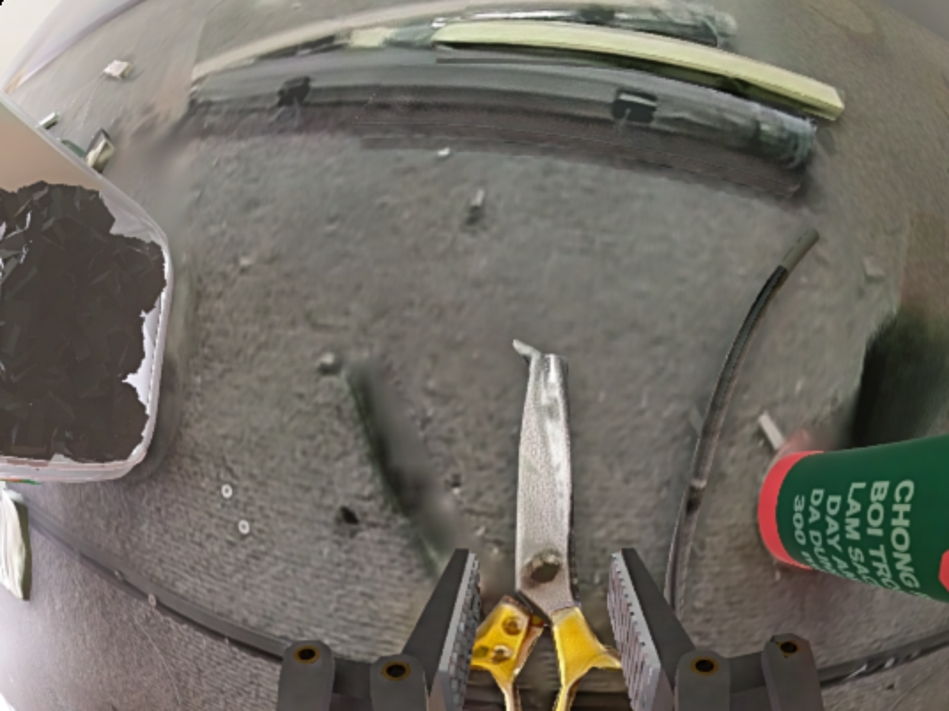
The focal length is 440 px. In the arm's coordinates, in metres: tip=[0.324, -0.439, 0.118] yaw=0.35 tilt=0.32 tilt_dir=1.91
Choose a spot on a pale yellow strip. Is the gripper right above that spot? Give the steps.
Pale yellow strip: at (588, 39)
Going straight down, the gripper lands at: (543, 565)
Gap right in the image ≈ 0.027 m
Gap up in the image ≈ 0.264 m
Image right, in the arm's axes = (cos(yaw), sin(yaw)) = (cos(0.35), sin(0.35)) = (0.939, 0.343)
Image up, in the arm's axes = (-sin(yaw), cos(yaw)) = (-0.343, 0.939)
Move = gap right × image right + gap up × image up = 0.027 × (0.939, 0.343) + 0.264 × (-0.343, 0.939) = (-0.065, 0.257) m
New position = tip + move = (0.324, -0.439) + (-0.065, 0.257) = (0.259, -0.182) m
Length of the move = √((-0.065)² + 0.257²) = 0.265 m
Lined up (within 0.02 m)? 0.265 ≥ 0.02, so no
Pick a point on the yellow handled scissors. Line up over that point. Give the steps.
Yellow handled scissors: at (547, 499)
Going straight down, the gripper lands at: (543, 565)
Gap right in the image ≈ 0.002 m
Gap up in the image ≈ 0.026 m
Image right, in the arm's axes = (cos(yaw), sin(yaw)) = (cos(0.35), sin(0.35)) = (0.939, 0.343)
Image up, in the arm's axes = (-sin(yaw), cos(yaw)) = (-0.343, 0.939)
Move = gap right × image right + gap up × image up = 0.002 × (0.939, 0.343) + 0.026 × (-0.343, 0.939) = (-0.007, 0.025) m
New position = tip + move = (0.324, -0.439) + (-0.007, 0.025) = (0.317, -0.414) m
Length of the move = √((-0.007)² + 0.025²) = 0.026 m
Lined up before the move (within 0.02 m)? 0.026 ≥ 0.02, so no
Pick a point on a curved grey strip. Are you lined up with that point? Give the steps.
Curved grey strip: at (682, 549)
Going straight down, the gripper lands at: (543, 565)
Gap right in the image ≈ 0.054 m
Gap up in the image ≈ 0.005 m
Image right, in the arm's axes = (cos(yaw), sin(yaw)) = (cos(0.35), sin(0.35)) = (0.939, 0.343)
Image up, in the arm's axes = (-sin(yaw), cos(yaw)) = (-0.343, 0.939)
Move = gap right × image right + gap up × image up = 0.054 × (0.939, 0.343) + 0.005 × (-0.343, 0.939) = (0.049, 0.023) m
New position = tip + move = (0.324, -0.439) + (0.049, 0.023) = (0.373, -0.416) m
Length of the move = √(0.049² + 0.023²) = 0.054 m
Lined up (within 0.02 m)? 0.054 ≥ 0.02, so no
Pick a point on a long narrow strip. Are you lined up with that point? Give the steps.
Long narrow strip: at (636, 13)
Going straight down, the gripper lands at: (543, 565)
Gap right in the image ≈ 0.060 m
Gap up in the image ≈ 0.303 m
Image right, in the arm's axes = (cos(yaw), sin(yaw)) = (cos(0.35), sin(0.35)) = (0.939, 0.343)
Image up, in the arm's axes = (-sin(yaw), cos(yaw)) = (-0.343, 0.939)
Move = gap right × image right + gap up × image up = 0.060 × (0.939, 0.343) + 0.303 × (-0.343, 0.939) = (-0.048, 0.305) m
New position = tip + move = (0.324, -0.439) + (-0.048, 0.305) = (0.276, -0.134) m
Length of the move = √((-0.048)² + 0.305²) = 0.309 m
Lined up (within 0.02 m)? 0.309 ≥ 0.02, so no
